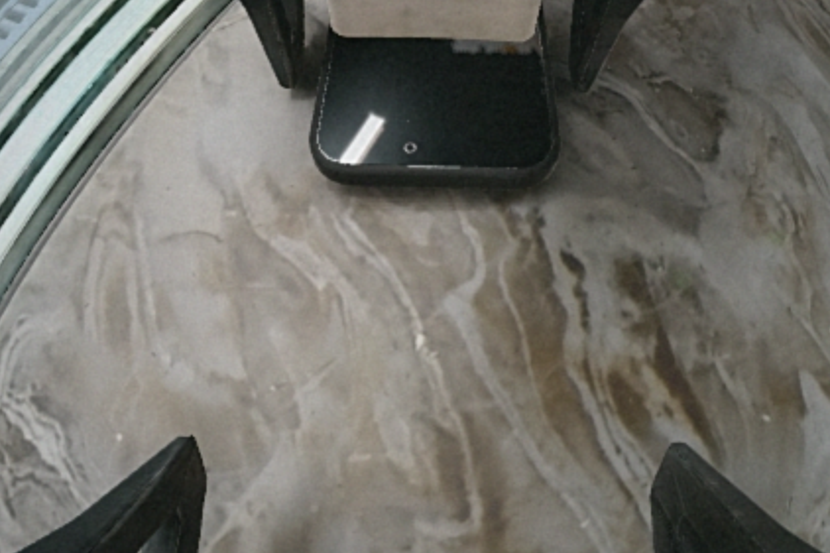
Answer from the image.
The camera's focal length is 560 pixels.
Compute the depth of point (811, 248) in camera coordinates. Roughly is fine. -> I'd say 0.16m.
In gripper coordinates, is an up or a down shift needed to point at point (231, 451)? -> You'd move down.
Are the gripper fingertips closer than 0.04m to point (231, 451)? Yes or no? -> No
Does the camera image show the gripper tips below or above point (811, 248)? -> The gripper tips appear below point (811, 248) in the camera image.
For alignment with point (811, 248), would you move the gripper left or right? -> That's right.
